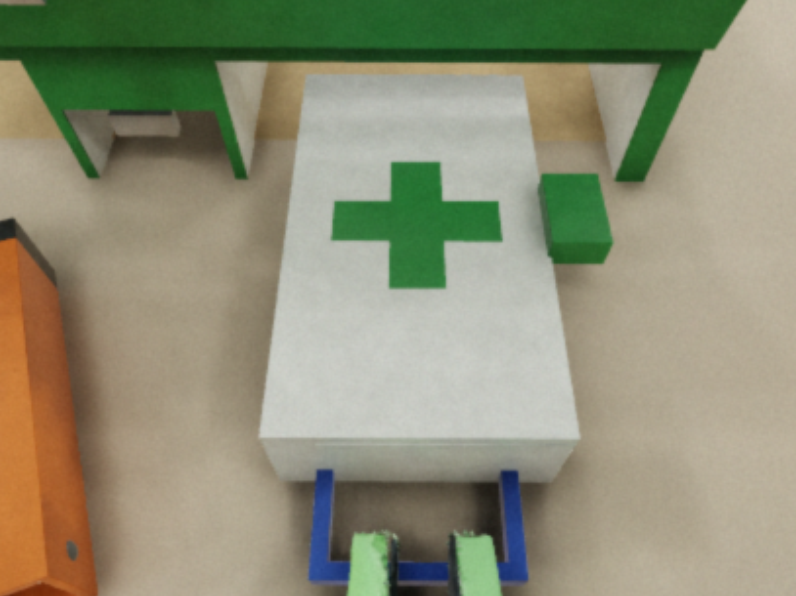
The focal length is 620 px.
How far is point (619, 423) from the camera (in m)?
0.163
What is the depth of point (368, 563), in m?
0.120
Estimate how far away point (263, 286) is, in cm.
18.6
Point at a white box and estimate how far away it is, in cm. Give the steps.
Position in the image: (442, 362)
Opposite edges: (276, 311), (567, 349)
Apparent size = √((567 − 276)² + (349 − 311)²) = 293 px
Actual size ≈ 6.8 cm
Depth = focal length × actual size ÷ apparent size = 620 × 6.8 ÷ 293 = 14.4 cm
